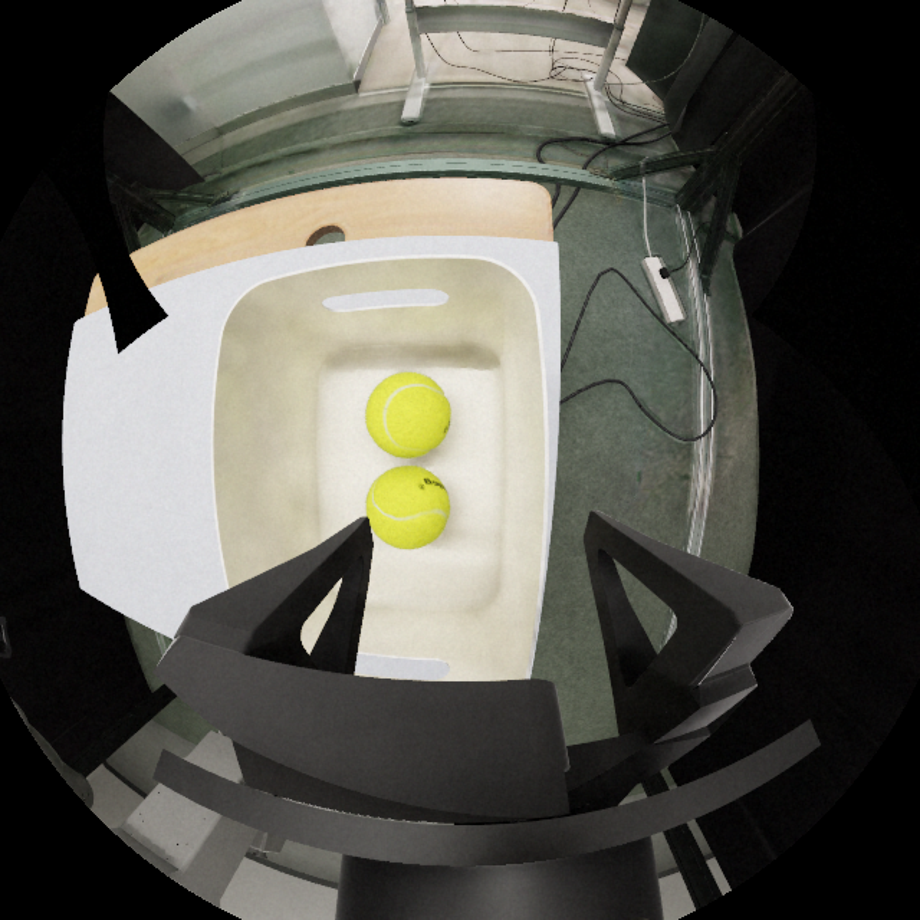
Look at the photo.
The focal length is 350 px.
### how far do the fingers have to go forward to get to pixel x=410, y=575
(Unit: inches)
For the fingertips to be even with pixel x=410, y=575, the arm must advance 4.8 inches.

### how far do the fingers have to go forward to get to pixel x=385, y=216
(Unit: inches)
For the fingertips to be even with pixel x=385, y=216, the arm must advance 12.2 inches.

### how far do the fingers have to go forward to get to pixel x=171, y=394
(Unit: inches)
For the fingertips to be even with pixel x=171, y=394, the arm must advance 8.6 inches.

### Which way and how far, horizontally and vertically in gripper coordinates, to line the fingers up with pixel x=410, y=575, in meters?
To line the gripper up with pixel x=410, y=575 in its own frame, it should move 0.053 meters left and 0.161 meters down.

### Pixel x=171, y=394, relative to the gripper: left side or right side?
To bring the tool in line with pixel x=171, y=394, nudge it left.

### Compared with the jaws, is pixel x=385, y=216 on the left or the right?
To bring the tool in line with pixel x=385, y=216, nudge it left.

